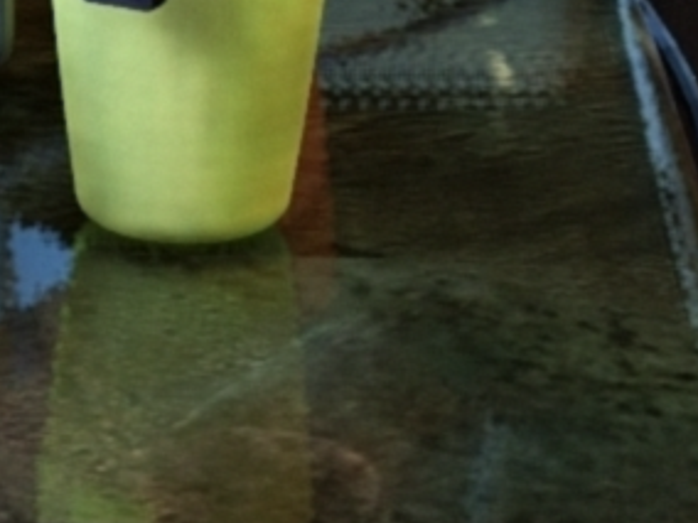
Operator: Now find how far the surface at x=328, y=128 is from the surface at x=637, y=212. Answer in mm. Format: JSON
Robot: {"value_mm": 110}
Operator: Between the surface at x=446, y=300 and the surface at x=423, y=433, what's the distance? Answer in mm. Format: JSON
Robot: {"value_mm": 95}
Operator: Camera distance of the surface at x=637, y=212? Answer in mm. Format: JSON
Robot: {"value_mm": 1100}
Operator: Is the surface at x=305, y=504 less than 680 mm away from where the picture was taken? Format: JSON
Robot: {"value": false}
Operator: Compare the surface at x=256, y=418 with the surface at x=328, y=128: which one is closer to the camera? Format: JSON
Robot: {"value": "surface at x=256, y=418"}
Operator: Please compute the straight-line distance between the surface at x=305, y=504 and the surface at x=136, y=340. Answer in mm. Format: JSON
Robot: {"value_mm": 112}
